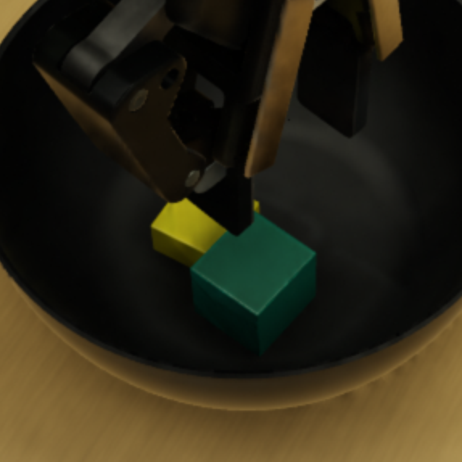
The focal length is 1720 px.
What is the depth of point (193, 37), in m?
0.43
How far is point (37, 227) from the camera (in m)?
0.54
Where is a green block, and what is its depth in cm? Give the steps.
Pixel: (250, 311)
Opposite edges: (213, 325), (294, 236)
Apparent span = √((294 - 213)² + (325 - 236)²) = 120 px
Actual span ≈ 4.0 cm
Depth = focal length · actual span / apparent span = 1720 · 4.0 / 120 = 57.3 cm
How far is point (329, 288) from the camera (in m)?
0.56
